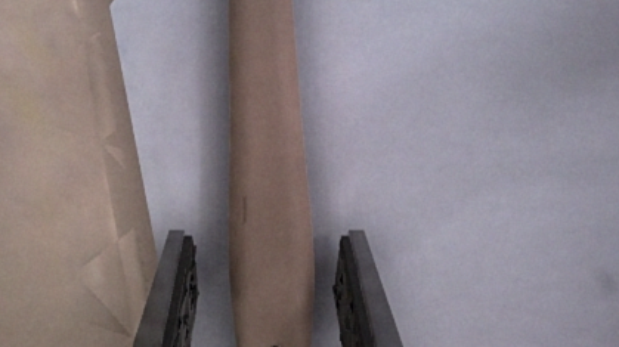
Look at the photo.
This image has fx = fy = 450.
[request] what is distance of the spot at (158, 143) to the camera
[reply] 12.8 centimeters
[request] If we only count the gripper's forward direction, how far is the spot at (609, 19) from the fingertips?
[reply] 3.8 centimeters
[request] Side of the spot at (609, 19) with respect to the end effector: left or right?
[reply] right
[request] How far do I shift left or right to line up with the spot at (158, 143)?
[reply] left: 3.0 centimeters
